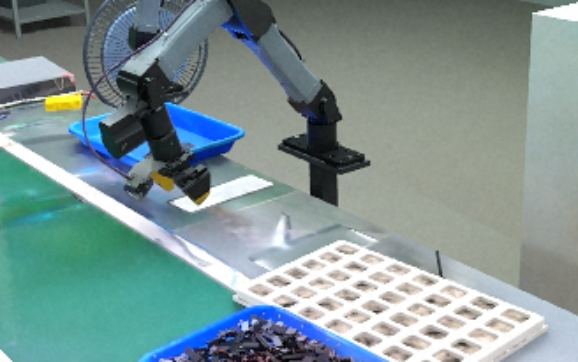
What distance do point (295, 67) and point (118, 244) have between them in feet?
1.631

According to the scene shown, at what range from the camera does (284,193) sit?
199.3cm

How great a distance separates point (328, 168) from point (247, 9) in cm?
38.9

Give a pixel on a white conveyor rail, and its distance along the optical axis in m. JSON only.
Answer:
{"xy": [219, 274], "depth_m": 1.669}

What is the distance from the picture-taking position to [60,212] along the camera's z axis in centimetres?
195.9

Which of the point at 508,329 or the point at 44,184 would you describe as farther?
the point at 44,184

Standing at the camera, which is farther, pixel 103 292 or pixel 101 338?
pixel 103 292

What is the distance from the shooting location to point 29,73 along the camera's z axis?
2734 millimetres

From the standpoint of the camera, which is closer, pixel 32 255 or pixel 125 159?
pixel 32 255

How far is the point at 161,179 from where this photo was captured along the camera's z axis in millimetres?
1954

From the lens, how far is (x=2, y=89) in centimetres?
260.7

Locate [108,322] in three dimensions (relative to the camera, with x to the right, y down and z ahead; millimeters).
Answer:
(-273, 213, 1547)

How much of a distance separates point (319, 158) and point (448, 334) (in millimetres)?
740

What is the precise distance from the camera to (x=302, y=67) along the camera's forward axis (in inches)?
79.58

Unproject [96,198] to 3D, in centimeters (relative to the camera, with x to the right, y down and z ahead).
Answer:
(-37.7, 3.4, 200.2)

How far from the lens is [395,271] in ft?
5.340

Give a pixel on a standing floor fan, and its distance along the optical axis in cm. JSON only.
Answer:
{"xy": [117, 30], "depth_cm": 298.8}

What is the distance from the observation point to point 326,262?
1653mm

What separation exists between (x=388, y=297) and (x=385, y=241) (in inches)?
9.28
